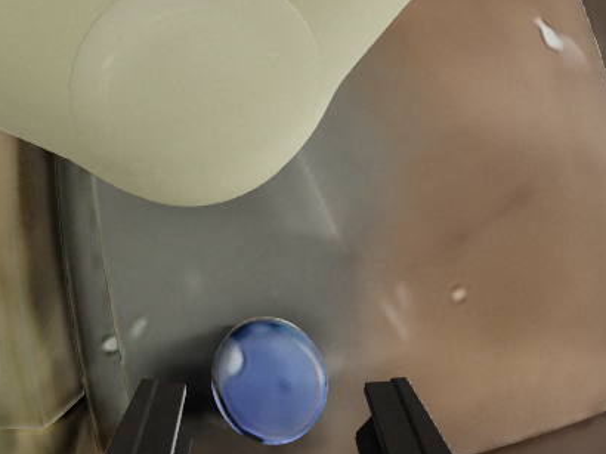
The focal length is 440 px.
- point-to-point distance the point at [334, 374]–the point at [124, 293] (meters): 0.072
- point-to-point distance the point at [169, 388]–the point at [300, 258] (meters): 0.057
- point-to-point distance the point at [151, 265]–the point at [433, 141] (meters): 0.102
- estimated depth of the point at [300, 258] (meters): 0.137
